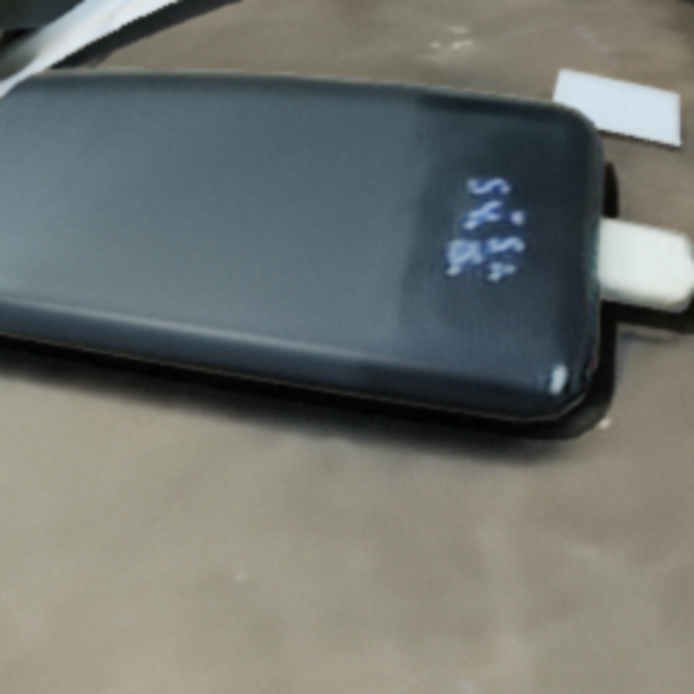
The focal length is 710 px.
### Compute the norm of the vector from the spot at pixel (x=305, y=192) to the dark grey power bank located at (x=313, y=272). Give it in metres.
They're about 0.018 m apart.

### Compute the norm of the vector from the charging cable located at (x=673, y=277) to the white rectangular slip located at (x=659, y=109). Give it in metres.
They're about 0.056 m apart.

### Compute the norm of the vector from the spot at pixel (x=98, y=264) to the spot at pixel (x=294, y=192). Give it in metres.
They're about 0.039 m apart.

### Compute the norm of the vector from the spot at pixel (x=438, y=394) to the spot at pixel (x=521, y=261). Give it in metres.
They're about 0.027 m apart.

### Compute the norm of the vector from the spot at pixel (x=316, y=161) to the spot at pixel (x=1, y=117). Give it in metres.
They're about 0.082 m apart.

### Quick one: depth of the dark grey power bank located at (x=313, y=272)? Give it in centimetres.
Looks like 11.9 cm.

